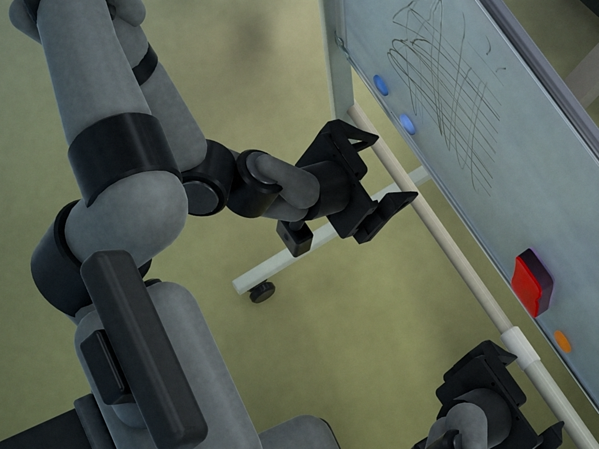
* **measured depth of the spot at 87,226:** 1.8 m
* **the spot at 503,105 / the spot at 575,121 distance:** 0.2 m
* **depth reading for the red whiteboard eraser at 536,275:** 2.2 m
* **the spot at 509,66 z distance from camera:** 2.0 m
* **camera range to the spot at 458,362:** 2.0 m
* **extra depth of the spot at 283,235 over the spot at 575,121:** 0.4 m
